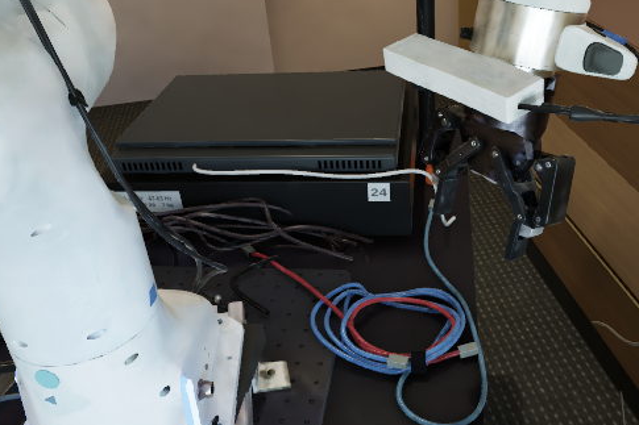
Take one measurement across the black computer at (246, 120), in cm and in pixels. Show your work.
Physical span ~ 39.8 cm
Edge pixels: (136, 118), (400, 125)
Span in pixels = sqrt((400 - 136)**2 + (125 - 118)**2) = 264 px
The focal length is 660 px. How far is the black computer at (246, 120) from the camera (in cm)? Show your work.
Distance = focal length * physical span / span in pixels = 660 * 39.8 / 264 = 99.5 cm
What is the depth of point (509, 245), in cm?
57.2
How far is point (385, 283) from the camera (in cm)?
84.2
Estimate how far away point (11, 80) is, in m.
0.32
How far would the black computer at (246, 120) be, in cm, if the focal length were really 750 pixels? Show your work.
Distance = focal length * physical span / span in pixels = 750 * 39.8 / 264 = 113.1 cm
